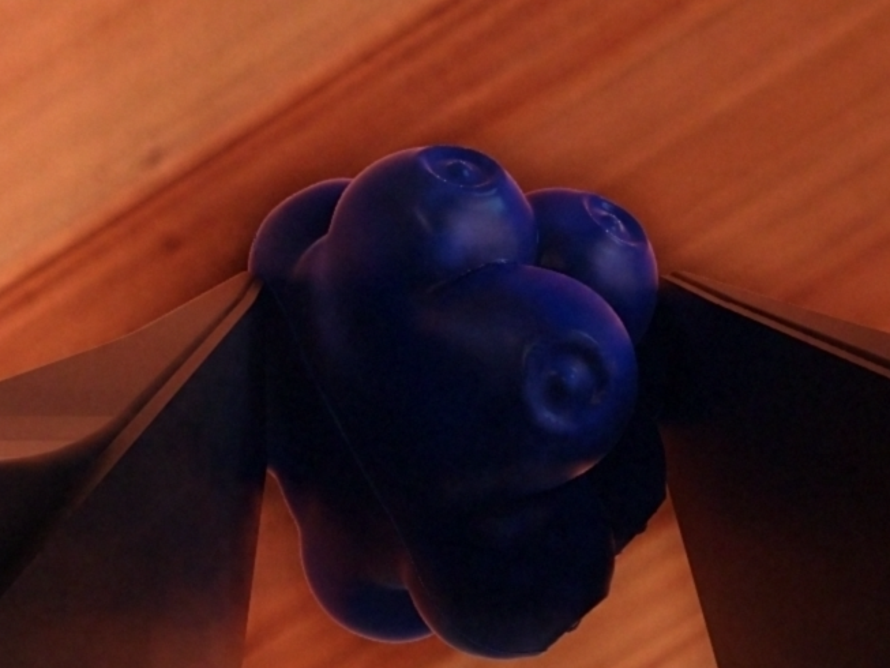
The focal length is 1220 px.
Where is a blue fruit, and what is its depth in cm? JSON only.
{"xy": [458, 292], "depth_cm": 9.2}
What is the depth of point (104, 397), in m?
0.063
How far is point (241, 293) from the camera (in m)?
0.102
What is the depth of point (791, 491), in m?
0.085
